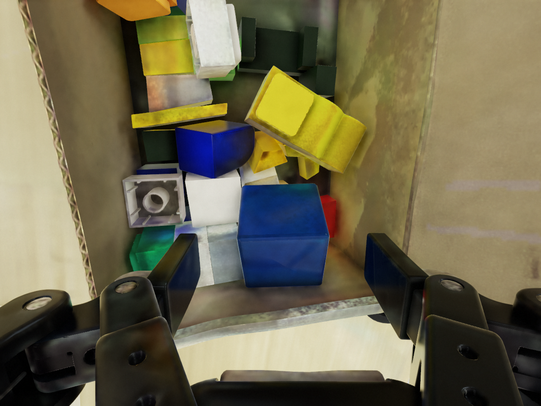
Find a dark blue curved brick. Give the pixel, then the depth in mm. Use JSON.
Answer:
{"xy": [200, 141], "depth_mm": 162}

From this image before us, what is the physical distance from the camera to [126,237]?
0.543ft

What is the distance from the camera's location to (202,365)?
273mm

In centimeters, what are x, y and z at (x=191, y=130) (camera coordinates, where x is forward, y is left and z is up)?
(16.3, 4.7, 4.3)

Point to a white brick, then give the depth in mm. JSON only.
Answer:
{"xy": [210, 20], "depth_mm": 132}

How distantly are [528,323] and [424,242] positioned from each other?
0.259 ft

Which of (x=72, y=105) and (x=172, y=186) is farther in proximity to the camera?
(x=172, y=186)

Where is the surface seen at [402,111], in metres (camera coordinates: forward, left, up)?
(0.143, -0.069, 0.048)

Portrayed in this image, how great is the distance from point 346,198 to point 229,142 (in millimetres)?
101

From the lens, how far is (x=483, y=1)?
0.10m

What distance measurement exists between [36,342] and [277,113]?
0.14 meters

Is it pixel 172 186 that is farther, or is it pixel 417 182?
pixel 172 186

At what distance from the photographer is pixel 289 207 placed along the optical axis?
0.517 ft

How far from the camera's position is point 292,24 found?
0.20 metres

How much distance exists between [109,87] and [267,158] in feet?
0.34

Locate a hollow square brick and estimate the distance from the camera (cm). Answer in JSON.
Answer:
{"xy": [161, 208], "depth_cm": 17.0}

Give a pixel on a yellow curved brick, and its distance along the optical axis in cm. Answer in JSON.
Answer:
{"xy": [330, 133], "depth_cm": 16.6}

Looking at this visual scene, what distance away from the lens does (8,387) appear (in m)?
0.06

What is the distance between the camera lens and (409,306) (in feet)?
0.26

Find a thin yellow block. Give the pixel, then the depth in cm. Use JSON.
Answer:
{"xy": [187, 112], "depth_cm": 16.0}

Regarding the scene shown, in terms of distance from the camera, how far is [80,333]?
64 mm
